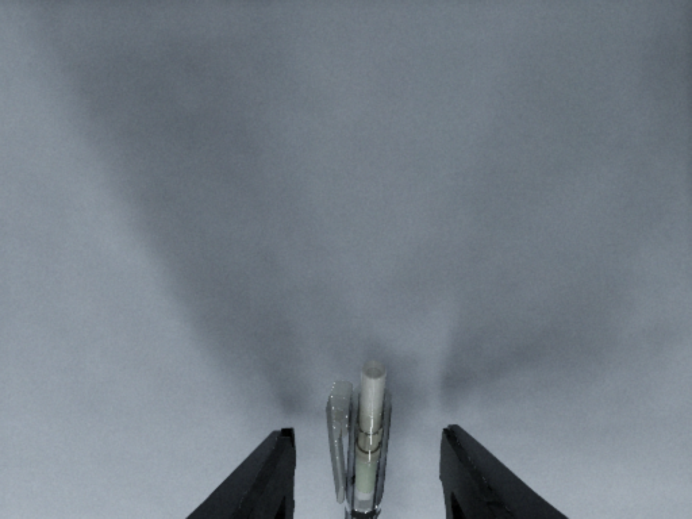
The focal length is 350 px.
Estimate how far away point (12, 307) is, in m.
0.074
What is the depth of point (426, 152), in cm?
5.6
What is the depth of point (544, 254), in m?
0.067
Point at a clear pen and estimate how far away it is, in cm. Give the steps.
Position in the image: (371, 446)
Opposite edges: (328, 439), (388, 439)
Span in the image = 388 - 328 = 60 px
Physical span ≈ 1.6 cm
Depth = focal length * physical span / span in the image = 350 * 1.6 / 60 = 9.3 cm
